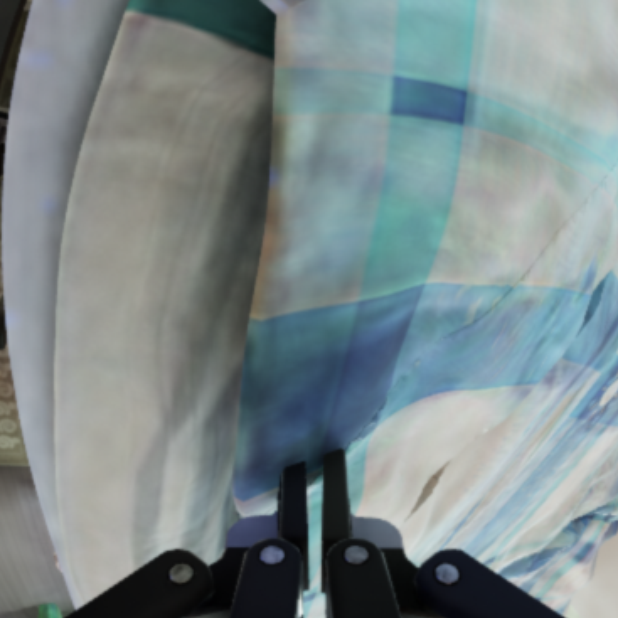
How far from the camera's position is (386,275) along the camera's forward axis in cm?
9.1

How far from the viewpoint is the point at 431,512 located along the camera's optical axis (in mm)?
213

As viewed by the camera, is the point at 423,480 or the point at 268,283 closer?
the point at 268,283

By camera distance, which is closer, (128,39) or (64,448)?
(128,39)

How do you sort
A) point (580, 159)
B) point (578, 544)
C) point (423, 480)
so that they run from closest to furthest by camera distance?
point (580, 159) → point (423, 480) → point (578, 544)

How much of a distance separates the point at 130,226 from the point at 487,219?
3.37 inches

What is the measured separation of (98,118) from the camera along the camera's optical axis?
8.9 cm

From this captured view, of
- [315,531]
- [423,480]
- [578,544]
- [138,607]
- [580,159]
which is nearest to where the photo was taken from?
[138,607]

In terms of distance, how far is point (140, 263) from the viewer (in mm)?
101

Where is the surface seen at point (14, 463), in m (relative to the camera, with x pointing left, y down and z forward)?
(1.139, 0.526, 1.258)

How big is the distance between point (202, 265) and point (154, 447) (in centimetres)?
5.6

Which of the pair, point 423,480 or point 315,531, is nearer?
point 315,531

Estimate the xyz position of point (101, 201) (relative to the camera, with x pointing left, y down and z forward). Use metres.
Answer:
(0.050, -0.028, 0.093)

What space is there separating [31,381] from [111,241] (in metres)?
0.080

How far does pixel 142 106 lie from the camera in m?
0.091

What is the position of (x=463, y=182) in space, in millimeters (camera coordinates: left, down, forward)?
(-35, -30, 90)

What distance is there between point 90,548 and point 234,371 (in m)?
0.106

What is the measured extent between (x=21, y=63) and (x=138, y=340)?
103mm

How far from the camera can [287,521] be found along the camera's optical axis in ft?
0.277

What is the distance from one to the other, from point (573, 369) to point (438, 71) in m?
0.185

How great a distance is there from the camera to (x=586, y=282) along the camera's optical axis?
0.469 ft

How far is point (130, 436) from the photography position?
116 mm

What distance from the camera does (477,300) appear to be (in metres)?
0.109
